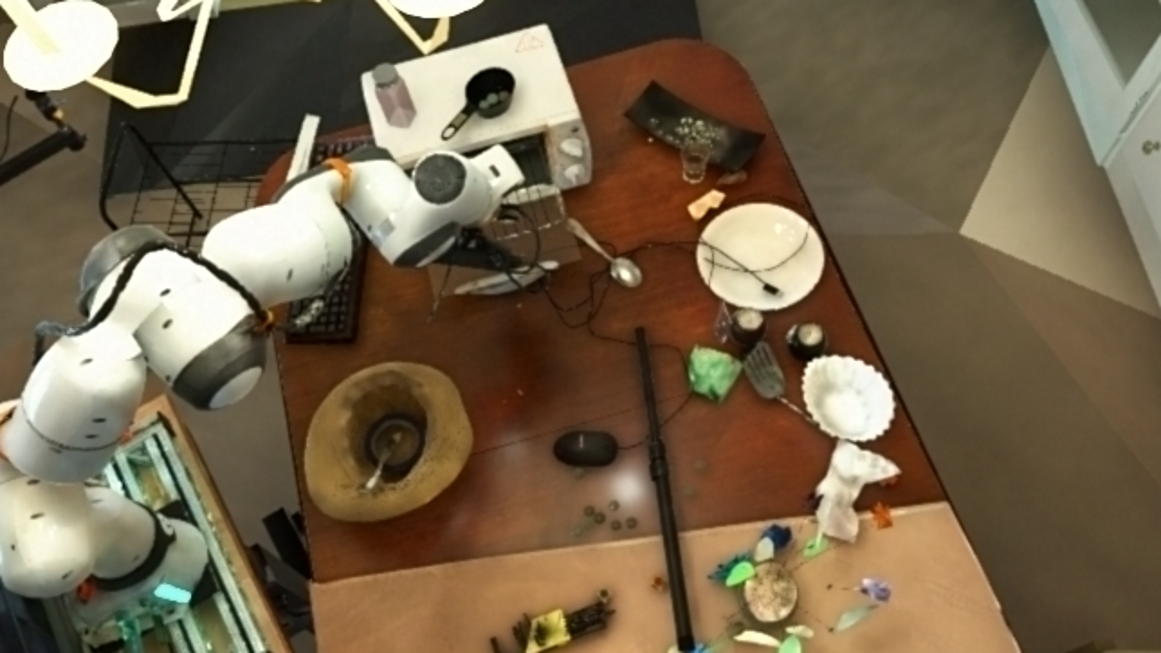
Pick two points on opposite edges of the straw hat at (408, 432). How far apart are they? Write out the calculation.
Physical size ≈ 27.6 cm
Edge pixels: (305, 467), (466, 413)
Size in the image = √((466 − 305)² + (467 − 413)²) = 170 px
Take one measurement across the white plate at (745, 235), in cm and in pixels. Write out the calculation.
Physical size ≈ 21.9 cm
Edge pixels: (697, 257), (823, 257)
Size in the image = 823 − 697 = 126 px
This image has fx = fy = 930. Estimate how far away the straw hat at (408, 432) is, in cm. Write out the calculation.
Distance from the camera = focal length × physical size ÷ size in the image = 930 × 27.6 ÷ 170 = 151.0 cm
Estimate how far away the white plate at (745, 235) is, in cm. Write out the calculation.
Distance from the camera = focal length × physical size ÷ size in the image = 930 × 21.9 ÷ 126 = 161.6 cm
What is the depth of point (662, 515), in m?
1.477
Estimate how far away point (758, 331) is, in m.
1.568
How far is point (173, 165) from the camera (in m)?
2.905
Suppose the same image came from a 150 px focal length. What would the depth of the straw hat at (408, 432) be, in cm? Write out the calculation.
Distance from the camera = focal length × physical size ÷ size in the image = 150 × 27.6 ÷ 170 = 24.4 cm
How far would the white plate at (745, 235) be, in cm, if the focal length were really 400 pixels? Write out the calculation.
Distance from the camera = focal length × physical size ÷ size in the image = 400 × 21.9 ÷ 126 = 69.5 cm
